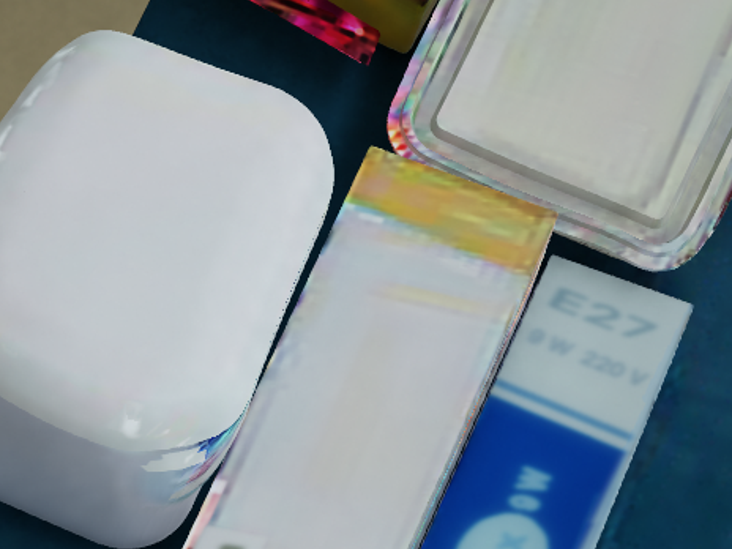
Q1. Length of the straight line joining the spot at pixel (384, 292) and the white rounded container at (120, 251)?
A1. Straight-line distance, the spot at pixel (384, 292) to the white rounded container at (120, 251): 0.11 m.

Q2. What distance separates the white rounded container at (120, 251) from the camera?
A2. The range from the camera to the white rounded container at (120, 251) is 1.36 m.

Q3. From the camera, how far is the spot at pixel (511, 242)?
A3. In this image, the depth of the spot at pixel (511, 242) is roughly 1.44 m.

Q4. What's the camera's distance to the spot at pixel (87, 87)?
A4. The spot at pixel (87, 87) lies at roughly 1.39 m from the camera.

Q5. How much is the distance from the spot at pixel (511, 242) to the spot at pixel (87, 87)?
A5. In the real scene, the spot at pixel (511, 242) and the spot at pixel (87, 87) are separated by 0.16 m, point to point.

